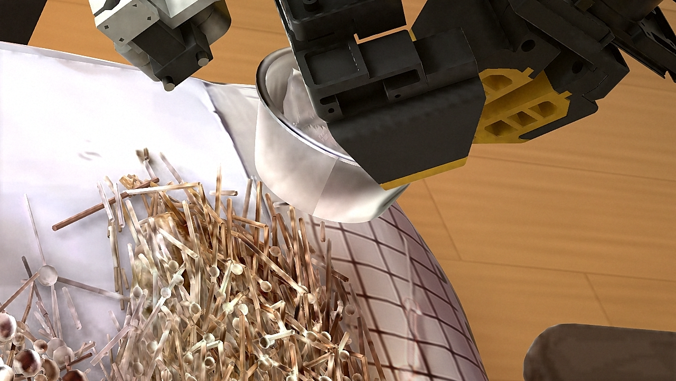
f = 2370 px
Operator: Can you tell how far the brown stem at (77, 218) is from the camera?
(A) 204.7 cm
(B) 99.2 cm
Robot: (B)
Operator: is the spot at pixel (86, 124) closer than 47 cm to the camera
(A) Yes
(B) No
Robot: (B)
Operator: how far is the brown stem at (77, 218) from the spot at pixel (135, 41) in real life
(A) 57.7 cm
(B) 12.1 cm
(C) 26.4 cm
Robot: (B)
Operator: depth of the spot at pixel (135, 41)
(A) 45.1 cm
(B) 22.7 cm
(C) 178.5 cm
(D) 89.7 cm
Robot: (D)
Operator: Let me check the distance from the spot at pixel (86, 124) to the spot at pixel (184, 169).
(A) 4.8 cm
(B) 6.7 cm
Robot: (A)
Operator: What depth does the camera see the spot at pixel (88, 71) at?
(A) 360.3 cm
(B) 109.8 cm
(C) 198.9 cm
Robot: (B)
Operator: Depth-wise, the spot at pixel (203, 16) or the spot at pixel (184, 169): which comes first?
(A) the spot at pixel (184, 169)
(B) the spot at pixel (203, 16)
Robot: (B)
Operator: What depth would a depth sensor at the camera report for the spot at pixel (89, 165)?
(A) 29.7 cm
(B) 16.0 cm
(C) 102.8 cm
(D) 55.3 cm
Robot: (C)
